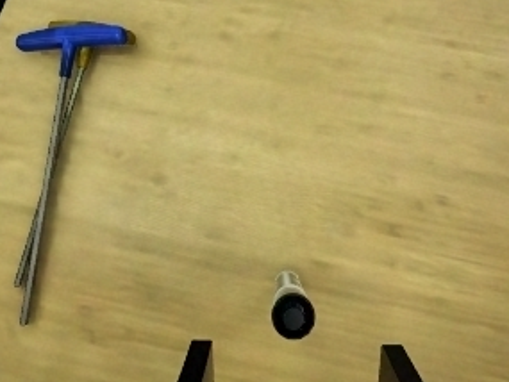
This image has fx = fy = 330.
> Nearer to the end effector: pixel 445,222 or the wrench at 86,58?
pixel 445,222
> Does the end effector need a leftward or rightward shift to align with pixel 218,309?
left
> How far must I push the gripper forward so the fingertips line up with pixel 218,309?
0.128 m
